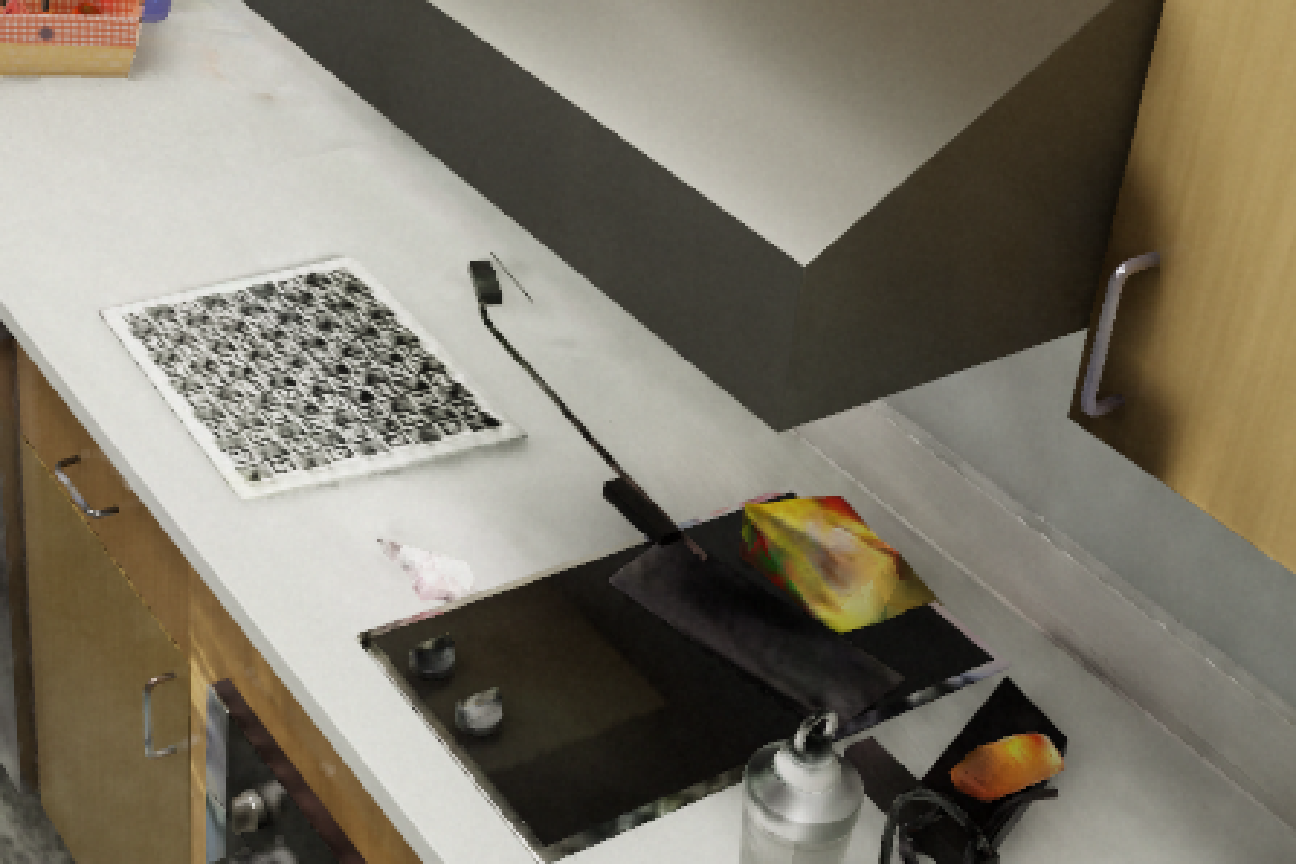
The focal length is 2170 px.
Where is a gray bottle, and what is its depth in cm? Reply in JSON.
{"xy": [781, 813], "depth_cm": 152.6}
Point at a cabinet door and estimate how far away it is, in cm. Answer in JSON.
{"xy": [134, 761], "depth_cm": 240.8}
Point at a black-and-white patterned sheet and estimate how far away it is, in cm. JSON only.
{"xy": [372, 389], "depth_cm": 225.6}
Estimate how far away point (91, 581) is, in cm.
240.2
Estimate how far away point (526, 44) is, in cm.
141.5
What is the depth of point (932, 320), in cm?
127.0
